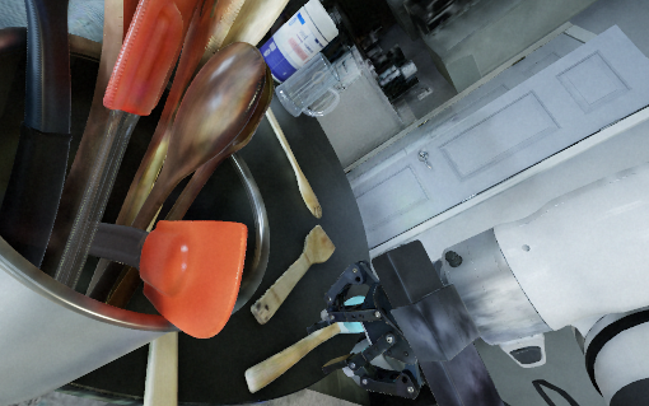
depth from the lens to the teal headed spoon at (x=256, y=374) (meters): 0.317
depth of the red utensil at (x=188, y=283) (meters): 0.100
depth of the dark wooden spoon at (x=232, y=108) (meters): 0.149
